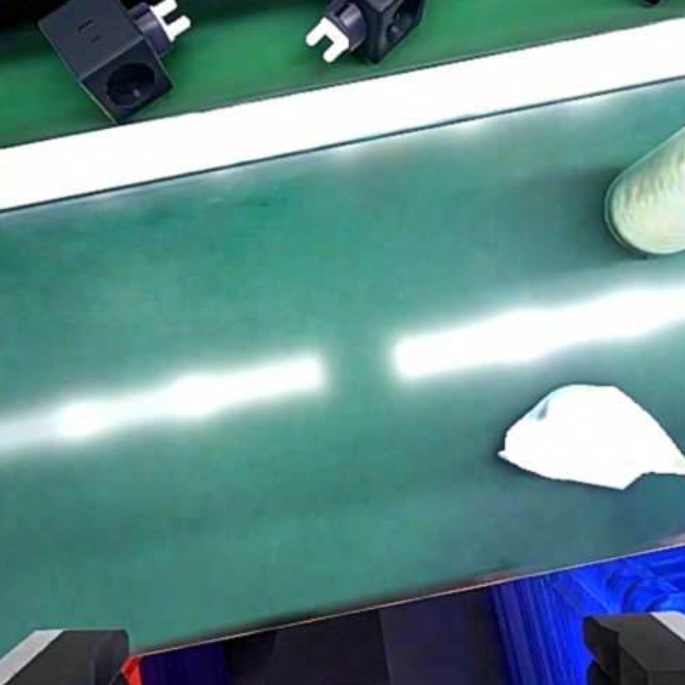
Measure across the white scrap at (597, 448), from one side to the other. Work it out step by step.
Real size ≈ 7.1 cm
Opposite edges: (592, 484), (608, 387)
Apparent size = sqrt((608 - 592)^2 + (484 - 387)^2) = 98 px
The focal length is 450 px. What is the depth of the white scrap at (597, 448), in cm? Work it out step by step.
Distance from the camera = focal length * real size / apparent size = 450 * 7.1 / 98 = 32.6 cm
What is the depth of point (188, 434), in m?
0.349
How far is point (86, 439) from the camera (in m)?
0.349
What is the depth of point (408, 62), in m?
0.374
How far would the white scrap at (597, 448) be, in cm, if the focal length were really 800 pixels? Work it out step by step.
Distance from the camera = focal length * real size / apparent size = 800 * 7.1 / 98 = 58.0 cm
